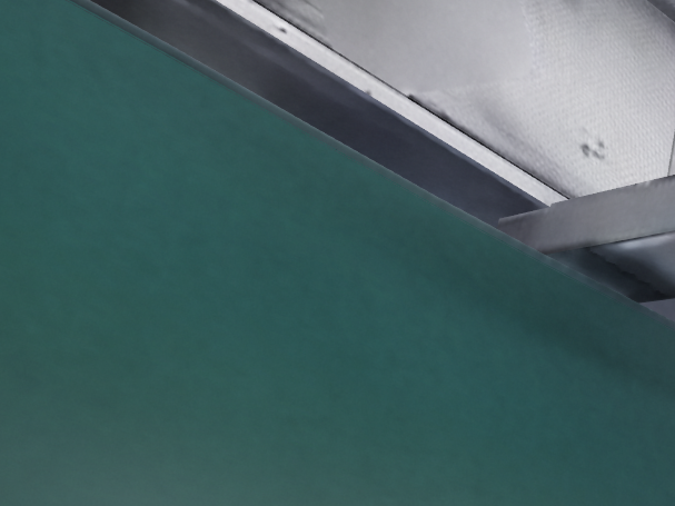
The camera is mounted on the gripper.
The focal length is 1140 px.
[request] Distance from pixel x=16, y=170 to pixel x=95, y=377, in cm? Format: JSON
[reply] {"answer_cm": 8.3}
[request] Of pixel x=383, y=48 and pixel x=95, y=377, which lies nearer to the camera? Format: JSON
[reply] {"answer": "pixel x=95, y=377"}
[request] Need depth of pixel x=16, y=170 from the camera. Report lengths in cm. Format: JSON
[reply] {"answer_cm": 41.6}
